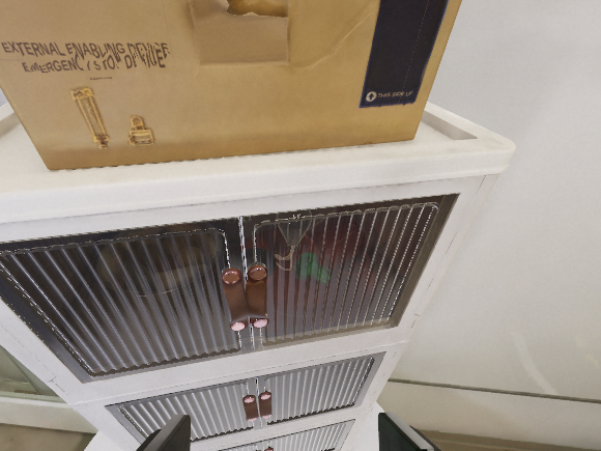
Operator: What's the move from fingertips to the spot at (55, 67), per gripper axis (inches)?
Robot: 5.6 inches to the left, 7.9 inches up and 0.3 inches forward to reach the spot at (55, 67).
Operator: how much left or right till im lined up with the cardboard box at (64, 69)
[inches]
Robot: 5.4 inches to the left, approximately.
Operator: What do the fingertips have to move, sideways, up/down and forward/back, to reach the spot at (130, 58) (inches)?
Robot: The fingertips need to go 3.8 inches to the left, 8.3 inches up and 0.4 inches forward.
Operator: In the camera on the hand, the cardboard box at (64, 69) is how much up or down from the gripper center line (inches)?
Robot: You need 7.9 inches up.
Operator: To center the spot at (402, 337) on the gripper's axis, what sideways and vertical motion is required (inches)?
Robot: Go 6.8 inches to the right and 0.0 inches up.
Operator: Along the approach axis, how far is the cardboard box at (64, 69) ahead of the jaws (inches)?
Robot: Estimated 0.4 inches.
